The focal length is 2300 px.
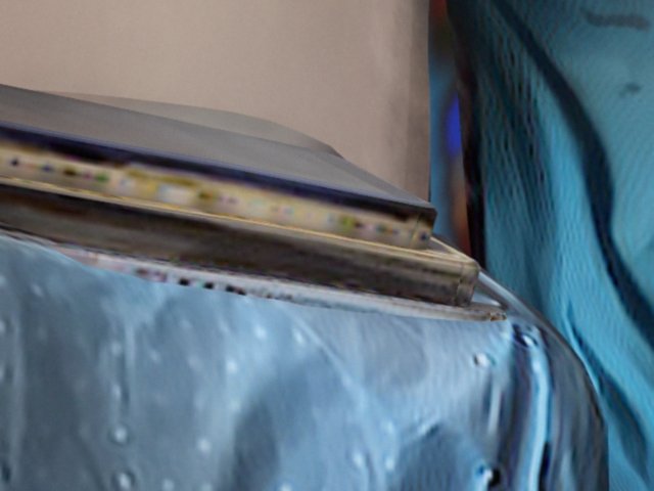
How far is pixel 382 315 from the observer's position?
529mm

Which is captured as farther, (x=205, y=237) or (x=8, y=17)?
(x=8, y=17)

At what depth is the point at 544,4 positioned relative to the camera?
27.67 inches

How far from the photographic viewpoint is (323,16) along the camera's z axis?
60.4 cm

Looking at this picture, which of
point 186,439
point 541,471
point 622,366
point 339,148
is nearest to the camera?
point 186,439

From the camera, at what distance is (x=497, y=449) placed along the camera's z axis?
523 millimetres

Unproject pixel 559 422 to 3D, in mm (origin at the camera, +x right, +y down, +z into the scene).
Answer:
(54, 41, 532)

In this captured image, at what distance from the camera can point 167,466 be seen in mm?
471

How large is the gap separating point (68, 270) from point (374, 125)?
0.18 metres

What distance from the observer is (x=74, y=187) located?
491 millimetres

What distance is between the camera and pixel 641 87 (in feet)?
2.27

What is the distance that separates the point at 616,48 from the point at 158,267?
0.25 meters

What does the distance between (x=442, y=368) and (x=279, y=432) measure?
51mm

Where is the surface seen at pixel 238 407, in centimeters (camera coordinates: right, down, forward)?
(-1.9, 3.4, 48.6)

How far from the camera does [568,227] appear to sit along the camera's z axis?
0.66 metres

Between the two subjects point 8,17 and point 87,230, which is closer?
point 87,230

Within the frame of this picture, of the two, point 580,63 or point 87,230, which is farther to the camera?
point 580,63

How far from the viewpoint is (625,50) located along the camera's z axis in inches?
27.86

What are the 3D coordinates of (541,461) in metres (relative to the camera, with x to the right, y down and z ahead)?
(0.049, 0.050, 0.527)

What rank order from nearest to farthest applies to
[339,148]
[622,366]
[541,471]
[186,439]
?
[186,439] < [541,471] < [339,148] < [622,366]

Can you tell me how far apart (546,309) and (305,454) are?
0.563ft

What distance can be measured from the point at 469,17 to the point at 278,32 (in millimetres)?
106

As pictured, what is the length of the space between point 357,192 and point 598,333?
156 mm
